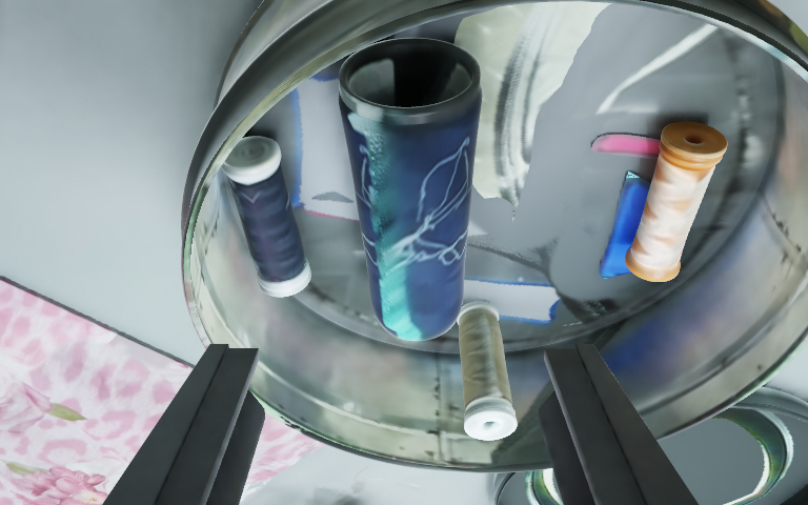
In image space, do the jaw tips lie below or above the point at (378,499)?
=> Above.
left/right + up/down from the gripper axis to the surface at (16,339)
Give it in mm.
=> 170 mm left and 54 mm down.
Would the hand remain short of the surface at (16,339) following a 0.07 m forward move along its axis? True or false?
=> True.
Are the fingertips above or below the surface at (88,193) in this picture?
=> Below.
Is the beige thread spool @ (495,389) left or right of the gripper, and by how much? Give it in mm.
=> 34 mm right.
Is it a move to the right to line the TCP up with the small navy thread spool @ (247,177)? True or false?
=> False.
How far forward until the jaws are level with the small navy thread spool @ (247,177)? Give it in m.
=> 0.048 m.
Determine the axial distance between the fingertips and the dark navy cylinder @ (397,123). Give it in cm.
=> 2.0 cm.
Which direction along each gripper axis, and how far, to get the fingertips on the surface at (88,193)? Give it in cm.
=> 11.3 cm left, 2.2 cm up and 7.8 cm forward.
